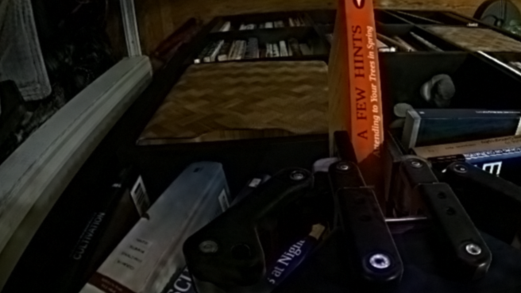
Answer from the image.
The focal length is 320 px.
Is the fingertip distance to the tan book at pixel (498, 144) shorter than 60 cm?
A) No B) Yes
B
